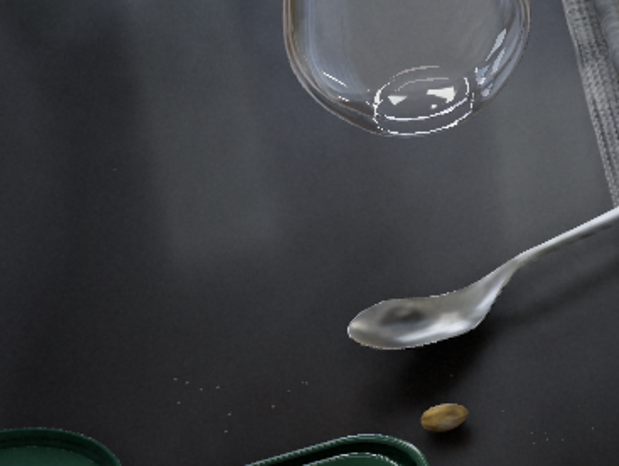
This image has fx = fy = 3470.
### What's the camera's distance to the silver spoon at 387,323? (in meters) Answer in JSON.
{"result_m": 1.2}

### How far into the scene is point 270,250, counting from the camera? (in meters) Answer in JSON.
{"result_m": 1.2}

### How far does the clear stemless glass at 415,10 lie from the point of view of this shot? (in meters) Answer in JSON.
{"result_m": 1.2}

